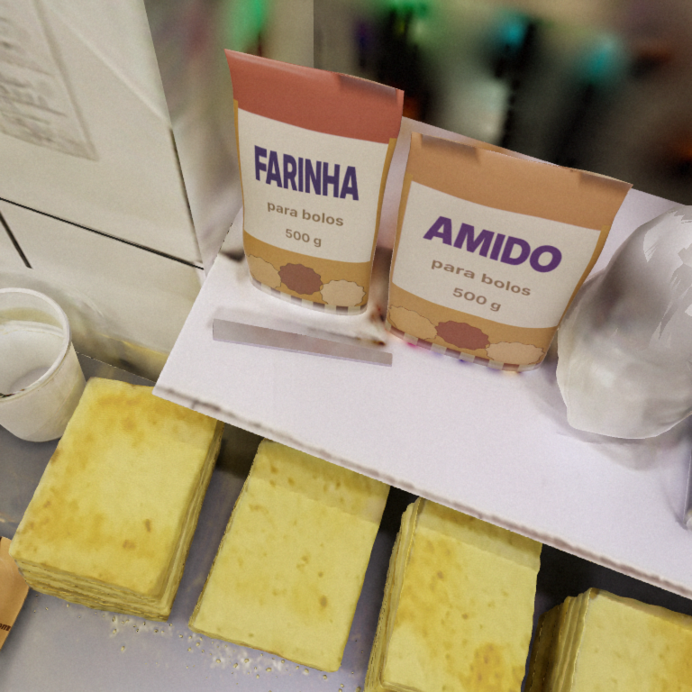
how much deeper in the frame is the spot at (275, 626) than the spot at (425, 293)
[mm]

About 137 millimeters.

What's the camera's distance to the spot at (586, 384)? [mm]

Depth: 459 millimeters.

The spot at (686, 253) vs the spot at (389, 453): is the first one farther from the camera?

No.

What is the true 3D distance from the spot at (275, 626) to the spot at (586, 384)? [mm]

Roughly 345 millimeters.

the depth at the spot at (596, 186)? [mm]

Estimated at 407 millimeters.

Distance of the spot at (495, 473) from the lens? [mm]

Depth: 497 millimeters.

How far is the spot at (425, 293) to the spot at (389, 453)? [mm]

Somewhere around 109 millimeters.

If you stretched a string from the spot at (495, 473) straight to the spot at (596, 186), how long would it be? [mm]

Around 197 millimeters.

